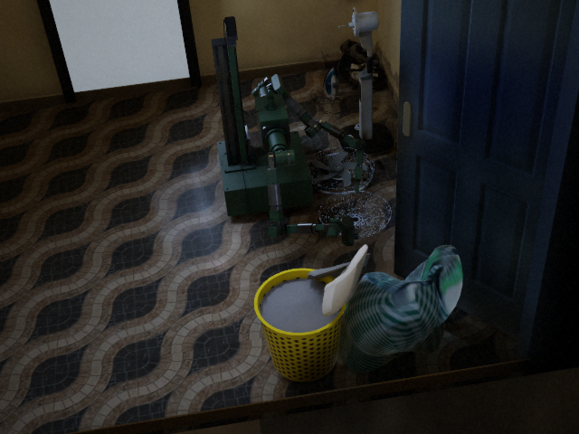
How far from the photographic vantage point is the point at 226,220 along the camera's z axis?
4809 mm

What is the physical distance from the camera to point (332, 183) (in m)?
5.00

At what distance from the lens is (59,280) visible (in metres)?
4.50

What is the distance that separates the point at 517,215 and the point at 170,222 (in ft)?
7.04

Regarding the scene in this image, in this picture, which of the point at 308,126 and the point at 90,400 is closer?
the point at 90,400

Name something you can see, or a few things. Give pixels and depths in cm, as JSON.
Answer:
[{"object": "grey fan blades", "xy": [334, 173], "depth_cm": 502.0}, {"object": "green striped bag", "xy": [401, 310], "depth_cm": 346.5}]

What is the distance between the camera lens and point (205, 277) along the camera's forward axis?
4.45 metres

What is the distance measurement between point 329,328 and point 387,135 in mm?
2051

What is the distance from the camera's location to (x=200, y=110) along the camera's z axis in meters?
5.76

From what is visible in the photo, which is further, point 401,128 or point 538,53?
point 401,128

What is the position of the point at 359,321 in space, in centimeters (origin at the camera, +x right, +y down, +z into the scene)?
(31.7, 47.2, 364.1)

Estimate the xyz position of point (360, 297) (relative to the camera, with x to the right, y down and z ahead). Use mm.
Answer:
(328, 374, 3726)

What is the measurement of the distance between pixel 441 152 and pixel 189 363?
1.60 m

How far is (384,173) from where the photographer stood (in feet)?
16.61

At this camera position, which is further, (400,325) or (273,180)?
(273,180)

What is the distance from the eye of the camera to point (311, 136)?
492.9cm

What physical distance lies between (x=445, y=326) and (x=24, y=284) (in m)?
2.31

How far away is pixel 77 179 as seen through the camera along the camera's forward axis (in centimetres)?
521.9
